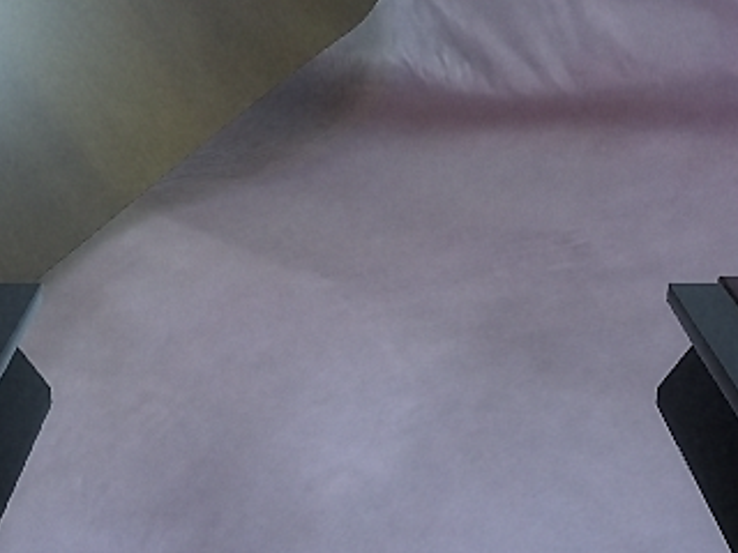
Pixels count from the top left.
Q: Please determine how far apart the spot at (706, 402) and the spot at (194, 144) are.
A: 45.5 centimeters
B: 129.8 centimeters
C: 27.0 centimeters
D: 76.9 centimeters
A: A
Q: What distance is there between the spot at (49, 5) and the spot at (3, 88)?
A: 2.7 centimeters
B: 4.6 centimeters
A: B
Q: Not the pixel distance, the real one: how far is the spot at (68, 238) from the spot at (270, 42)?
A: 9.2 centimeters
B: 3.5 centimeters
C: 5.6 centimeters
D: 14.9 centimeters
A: D
